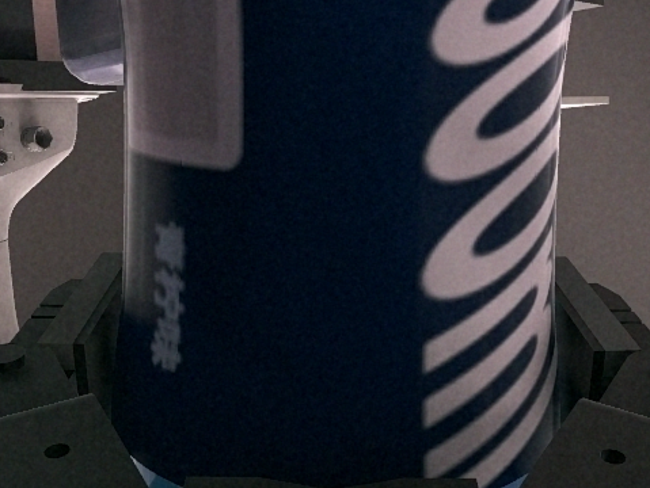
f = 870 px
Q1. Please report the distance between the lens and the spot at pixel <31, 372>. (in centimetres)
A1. ~11.1 centimetres

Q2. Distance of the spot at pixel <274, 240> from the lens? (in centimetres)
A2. ~10.6 centimetres

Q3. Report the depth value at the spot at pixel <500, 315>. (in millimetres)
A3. ~114 millimetres

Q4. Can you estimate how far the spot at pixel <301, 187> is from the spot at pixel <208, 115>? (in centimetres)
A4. ~1.5 centimetres

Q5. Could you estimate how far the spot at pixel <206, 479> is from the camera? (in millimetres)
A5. ~94 millimetres

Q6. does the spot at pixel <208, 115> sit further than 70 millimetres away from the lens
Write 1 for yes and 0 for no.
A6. 1

